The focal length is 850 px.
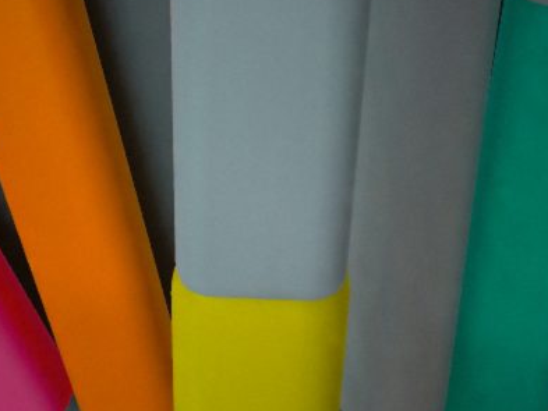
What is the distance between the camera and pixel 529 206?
0.093 m

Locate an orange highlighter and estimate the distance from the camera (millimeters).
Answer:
[66, 243], 99 millimeters

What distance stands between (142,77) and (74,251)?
0.022 metres

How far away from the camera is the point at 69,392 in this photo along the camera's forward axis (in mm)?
116

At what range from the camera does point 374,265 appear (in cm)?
9.8

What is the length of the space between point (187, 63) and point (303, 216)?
13mm

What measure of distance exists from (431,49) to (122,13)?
0.037 metres

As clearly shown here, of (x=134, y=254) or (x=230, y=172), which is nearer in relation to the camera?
(x=230, y=172)

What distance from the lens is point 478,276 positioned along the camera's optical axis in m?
0.099

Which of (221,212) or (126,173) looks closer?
(221,212)

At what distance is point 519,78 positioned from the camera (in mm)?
88

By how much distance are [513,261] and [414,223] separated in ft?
0.041

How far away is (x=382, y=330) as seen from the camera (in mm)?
102

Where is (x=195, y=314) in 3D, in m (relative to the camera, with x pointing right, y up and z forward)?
(-0.006, -0.008, 0.063)

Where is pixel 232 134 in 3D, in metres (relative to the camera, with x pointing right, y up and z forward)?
(-0.003, 0.005, 0.056)

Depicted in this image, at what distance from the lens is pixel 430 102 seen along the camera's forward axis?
89 millimetres

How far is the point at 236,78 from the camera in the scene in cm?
5.4
